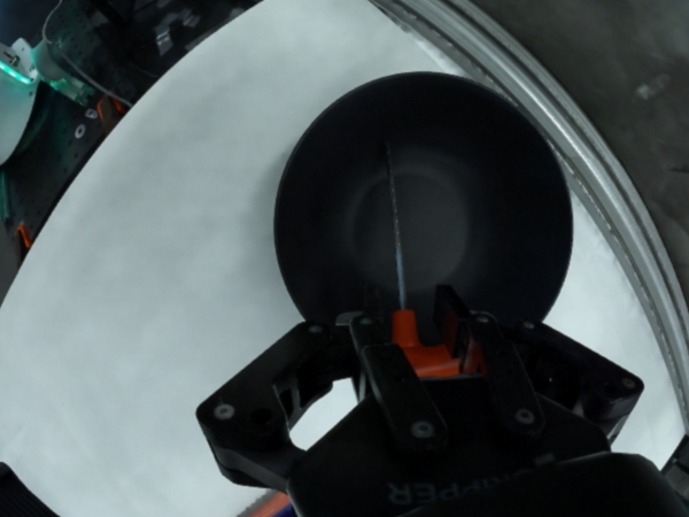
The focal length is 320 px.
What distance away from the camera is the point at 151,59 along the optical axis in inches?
11.45

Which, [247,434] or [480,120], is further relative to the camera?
[480,120]

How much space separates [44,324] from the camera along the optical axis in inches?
8.05

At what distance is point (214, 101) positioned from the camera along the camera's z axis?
0.204 metres

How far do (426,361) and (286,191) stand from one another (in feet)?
0.367

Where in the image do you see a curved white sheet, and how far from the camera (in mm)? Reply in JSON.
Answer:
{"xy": [48, 71], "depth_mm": 217}

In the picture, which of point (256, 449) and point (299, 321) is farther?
point (299, 321)

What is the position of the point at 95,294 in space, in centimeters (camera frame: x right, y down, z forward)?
(-21.8, 3.1, 21.7)

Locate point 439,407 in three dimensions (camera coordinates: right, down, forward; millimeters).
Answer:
(24, 38, 73)

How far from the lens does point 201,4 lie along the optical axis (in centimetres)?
28.8

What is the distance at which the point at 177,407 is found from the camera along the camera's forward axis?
0.743 ft

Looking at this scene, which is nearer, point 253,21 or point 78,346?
point 253,21

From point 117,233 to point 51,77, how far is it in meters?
0.282

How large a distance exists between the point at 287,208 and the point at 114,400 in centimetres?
25.4

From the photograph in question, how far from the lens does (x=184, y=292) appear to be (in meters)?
0.223

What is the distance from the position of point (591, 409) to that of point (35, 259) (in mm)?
389

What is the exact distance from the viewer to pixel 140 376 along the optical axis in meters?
0.225

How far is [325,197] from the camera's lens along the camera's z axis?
0.679ft
